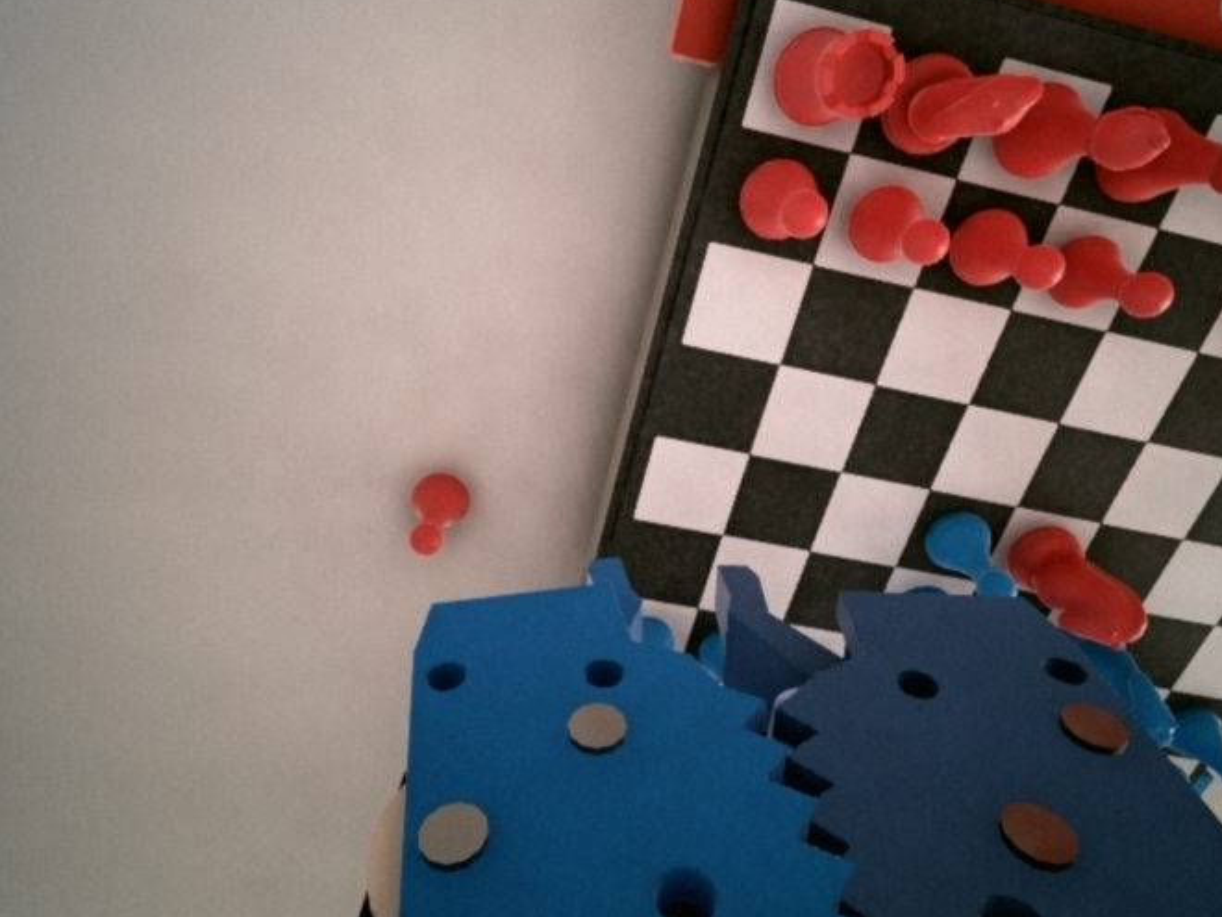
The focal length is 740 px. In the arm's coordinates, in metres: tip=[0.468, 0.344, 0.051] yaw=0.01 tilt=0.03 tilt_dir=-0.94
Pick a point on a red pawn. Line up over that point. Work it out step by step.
Red pawn: at (439, 491)
Where the gripper would land: (615, 422)
Gap right in the image ≈ -0.043 m
Gap up in the image ≈ -0.016 m
Image right, in the arm's axes = (cos(yaw), sin(yaw)) = (cos(0.01), sin(0.01)) = (1.000, 0.010)
Image up, in the arm's axes = (-sin(yaw), cos(yaw)) = (-0.010, 1.000)
Move = gap right × image right + gap up × image up = -0.043 × (1.000, 0.010) + (-0.016) × (-0.010, 1.000) = (-0.043, -0.016) m
New position = tip + move = (0.468, 0.344) + (-0.043, -0.016) = (0.425, 0.328) m
Distance to move = √((-0.043)² + (-0.016)²) = 0.046 m
Lined up to begin with (within 0.02 m)? 0.046 ≥ 0.02, so no
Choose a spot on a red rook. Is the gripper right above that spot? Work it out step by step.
Red rook: at (860, 87)
Where the gripper would land: (615, 422)
Gap right in the image ≈ 0.036 m
Gap up in the image ≈ 0.075 m
Image right, in the arm's axes = (cos(yaw), sin(yaw)) = (cos(0.01), sin(0.01)) = (1.000, 0.010)
Image up, in the arm's axes = (-sin(yaw), cos(yaw)) = (-0.010, 1.000)
Move = gap right × image right + gap up × image up = 0.036 × (1.000, 0.010) + 0.075 × (-0.010, 1.000) = (0.035, 0.075) m
New position = tip + move = (0.468, 0.344) + (0.035, 0.075) = (0.503, 0.419) m
Distance to move = √(0.035² + 0.075²) = 0.083 m
Lined up (within 0.02 m)? 0.083 ≥ 0.02, so no
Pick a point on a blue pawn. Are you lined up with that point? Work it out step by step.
Blue pawn: at (1187, 738)
Where the gripper would land: (615, 422)
Gap right in the image ≈ 0.150 m
Gap up in the image ≈ -0.081 m
Image right, in the arm's axes = (cos(yaw), sin(yaw)) = (cos(0.01), sin(0.01)) = (1.000, 0.010)
Image up, in the arm's axes = (-sin(yaw), cos(yaw)) = (-0.010, 1.000)
Move = gap right × image right + gap up × image up = 0.150 × (1.000, 0.010) + (-0.081) × (-0.010, 1.000) = (0.151, -0.080) m
New position = tip + move = (0.468, 0.344) + (0.151, -0.080) = (0.619, 0.264) m
Distance to move = √(0.151² + (-0.080)²) = 0.171 m
Lined up (within 0.02 m)? 0.171 ≥ 0.02, so no
